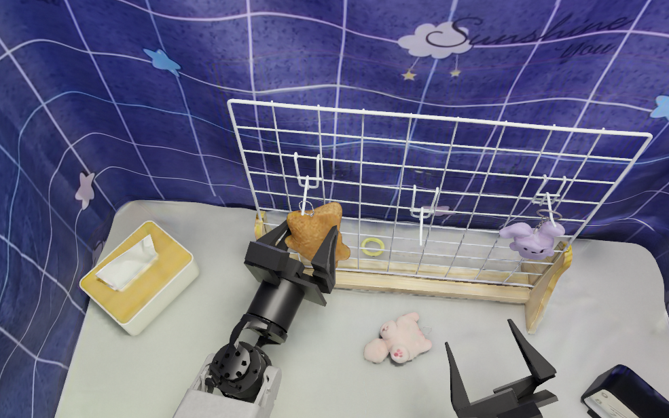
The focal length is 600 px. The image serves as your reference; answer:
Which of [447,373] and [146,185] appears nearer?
[447,373]

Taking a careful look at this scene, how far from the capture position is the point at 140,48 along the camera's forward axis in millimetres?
722

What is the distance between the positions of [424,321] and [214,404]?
465mm

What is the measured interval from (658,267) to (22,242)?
3.413ft

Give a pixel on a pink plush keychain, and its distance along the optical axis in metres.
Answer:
[406, 332], 0.991 metres

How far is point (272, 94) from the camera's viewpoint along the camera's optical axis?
0.742m

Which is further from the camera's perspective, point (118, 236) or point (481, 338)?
point (118, 236)

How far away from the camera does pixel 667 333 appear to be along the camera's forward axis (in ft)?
3.359

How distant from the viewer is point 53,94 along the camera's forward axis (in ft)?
2.767

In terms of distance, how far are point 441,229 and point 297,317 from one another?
313 millimetres

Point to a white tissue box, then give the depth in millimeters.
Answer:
[182,277], 1020 millimeters

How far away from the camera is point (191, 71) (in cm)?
72.3

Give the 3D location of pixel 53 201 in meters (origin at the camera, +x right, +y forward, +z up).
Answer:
(-0.432, 0.924, 0.011)

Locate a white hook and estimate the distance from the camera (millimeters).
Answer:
(304, 199), 745 millimeters

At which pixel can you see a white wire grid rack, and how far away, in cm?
[543, 273], 96.6 cm

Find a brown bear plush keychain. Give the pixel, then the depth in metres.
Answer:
[310, 236], 0.786 metres

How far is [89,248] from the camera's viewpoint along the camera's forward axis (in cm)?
107.8

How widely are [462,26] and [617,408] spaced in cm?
64.9

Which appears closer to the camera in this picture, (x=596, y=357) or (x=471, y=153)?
(x=471, y=153)

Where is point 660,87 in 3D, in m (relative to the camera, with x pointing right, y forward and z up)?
(0.386, 0.713, 0.144)

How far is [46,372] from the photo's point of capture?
945 mm

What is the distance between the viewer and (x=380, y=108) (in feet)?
2.553
